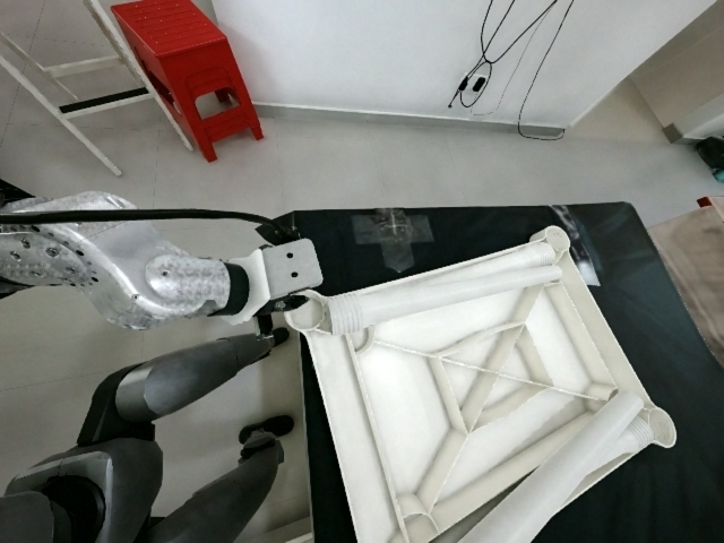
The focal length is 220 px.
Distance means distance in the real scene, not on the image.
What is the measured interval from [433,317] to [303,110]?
1.544 m

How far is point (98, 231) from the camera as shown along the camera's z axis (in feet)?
0.430

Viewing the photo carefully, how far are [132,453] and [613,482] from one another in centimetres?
74.9

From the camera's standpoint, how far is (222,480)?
16.77 inches

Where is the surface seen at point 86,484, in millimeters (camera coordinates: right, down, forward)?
(-316, 245, 252)

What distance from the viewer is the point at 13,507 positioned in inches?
6.89

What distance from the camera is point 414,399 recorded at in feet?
1.139

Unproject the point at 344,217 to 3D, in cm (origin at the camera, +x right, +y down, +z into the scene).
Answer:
(-3.4, -10.3, 42.1)

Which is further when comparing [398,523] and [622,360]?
[622,360]

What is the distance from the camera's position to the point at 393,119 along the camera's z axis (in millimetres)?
1542

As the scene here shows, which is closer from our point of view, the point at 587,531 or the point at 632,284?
the point at 587,531

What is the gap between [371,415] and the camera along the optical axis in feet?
0.982

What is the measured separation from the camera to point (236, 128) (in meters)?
1.180

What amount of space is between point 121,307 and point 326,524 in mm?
355

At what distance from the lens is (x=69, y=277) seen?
0.133 m

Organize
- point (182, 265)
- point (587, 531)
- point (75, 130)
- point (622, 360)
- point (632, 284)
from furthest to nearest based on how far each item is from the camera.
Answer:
point (75, 130) → point (632, 284) → point (622, 360) → point (587, 531) → point (182, 265)

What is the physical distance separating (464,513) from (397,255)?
0.378m
